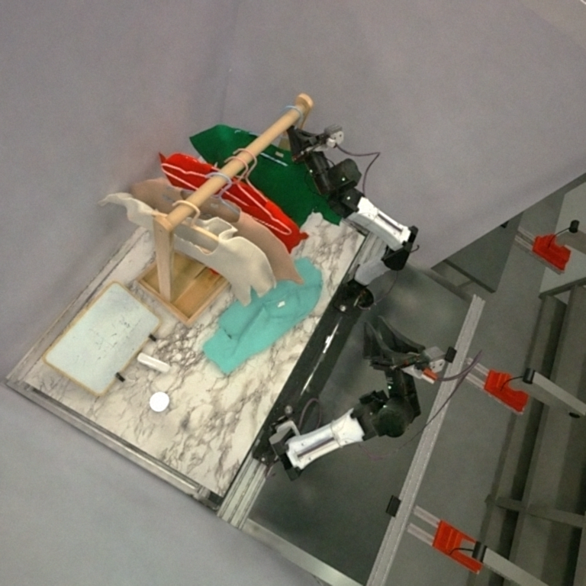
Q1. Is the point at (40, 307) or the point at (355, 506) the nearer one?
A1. The point at (40, 307)

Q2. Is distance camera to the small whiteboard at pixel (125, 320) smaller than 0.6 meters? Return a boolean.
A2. False

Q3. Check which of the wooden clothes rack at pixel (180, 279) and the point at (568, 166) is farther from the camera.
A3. The wooden clothes rack at pixel (180, 279)

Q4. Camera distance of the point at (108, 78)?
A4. 0.833 meters

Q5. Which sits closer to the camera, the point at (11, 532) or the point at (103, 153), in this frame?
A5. The point at (11, 532)

